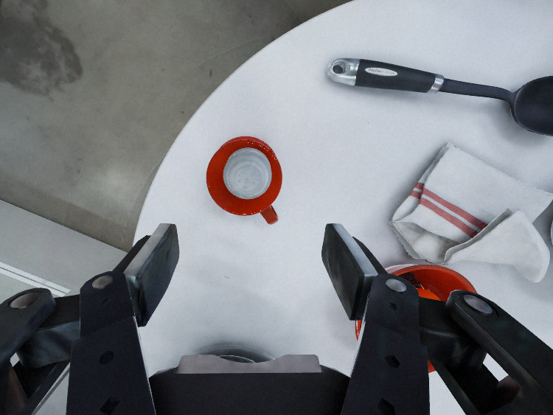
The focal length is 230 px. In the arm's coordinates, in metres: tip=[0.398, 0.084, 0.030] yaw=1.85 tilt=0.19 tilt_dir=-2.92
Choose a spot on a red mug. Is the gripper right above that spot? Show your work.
Red mug: pixel (248, 204)
Going straight down, the gripper lands at: (249, 192)
Offset right in the picture ~ 0.000 m
Offset up in the picture ~ -0.015 m
Picture right, in the arm's axes = (cos(yaw), sin(yaw)) = (cos(1.85), sin(1.85)) = (-0.276, 0.961)
Picture up, in the arm's axes = (-sin(yaw), cos(yaw)) = (-0.961, -0.276)
Move = offset right * picture right + offset up * picture up = 0.000 * (-0.276, 0.961) + (-0.015) * (-0.961, -0.276) = (0.014, 0.004) m
New position = tip + move = (0.398, 0.084) + (0.014, 0.004) = (0.412, 0.088) m
Length of the move = sqrt(0.014**2 + 0.004**2) = 0.015 m
Lined up (within 0.02 m)? 0.015 < 0.02, so yes
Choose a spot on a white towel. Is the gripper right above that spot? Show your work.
White towel: pixel (486, 220)
Going straight down, the gripper lands at: (249, 192)
Offset right in the picture ~ 0.302 m
Offset up in the picture ~ -0.047 m
Picture right, in the arm's axes = (cos(yaw), sin(yaw)) = (cos(1.85), sin(1.85)) = (-0.276, 0.961)
Picture up, in the arm's axes = (-sin(yaw), cos(yaw)) = (-0.961, -0.276)
Move = offset right * picture right + offset up * picture up = 0.302 * (-0.276, 0.961) + (-0.047) * (-0.961, -0.276) = (-0.038, 0.303) m
New position = tip + move = (0.398, 0.084) + (-0.038, 0.303) = (0.360, 0.387) m
Length of the move = sqrt((-0.038)**2 + 0.303**2) = 0.305 m
Lined up (within 0.02 m)? 0.305 >= 0.02, so no
